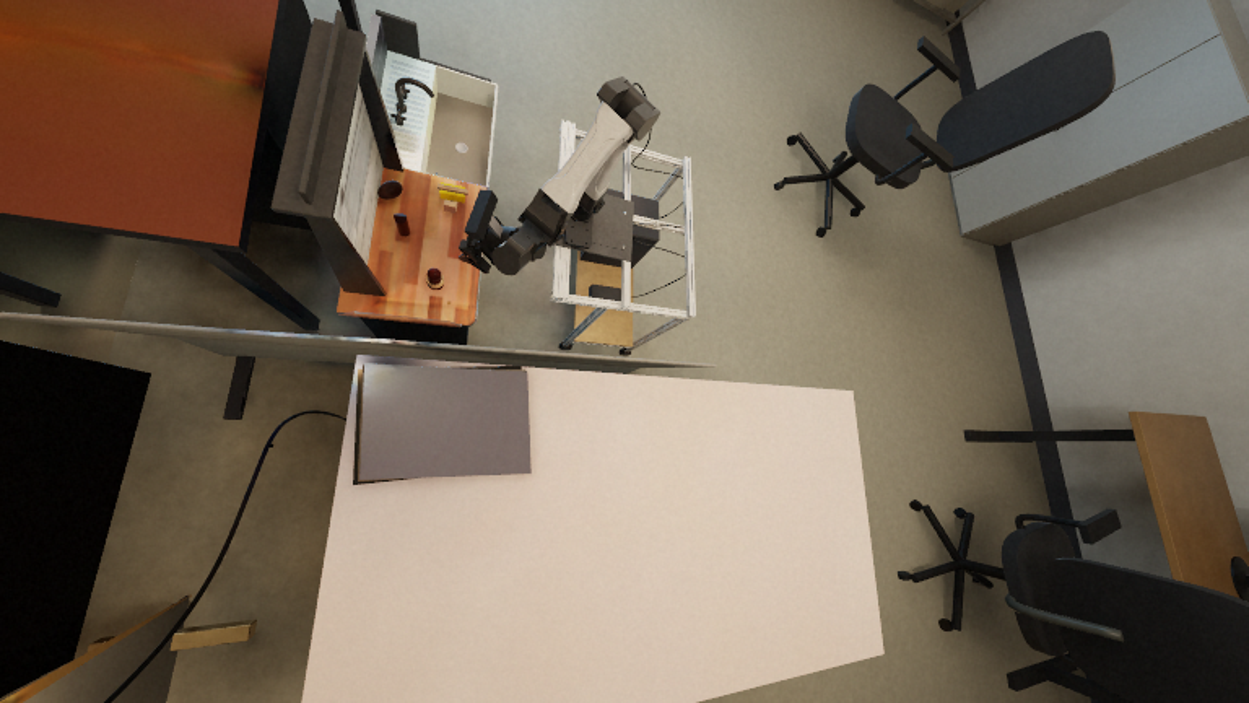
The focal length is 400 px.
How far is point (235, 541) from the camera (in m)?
1.162
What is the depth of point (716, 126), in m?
2.226
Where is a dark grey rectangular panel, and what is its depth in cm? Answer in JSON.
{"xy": [488, 432], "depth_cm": 80.5}
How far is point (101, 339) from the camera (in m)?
1.146
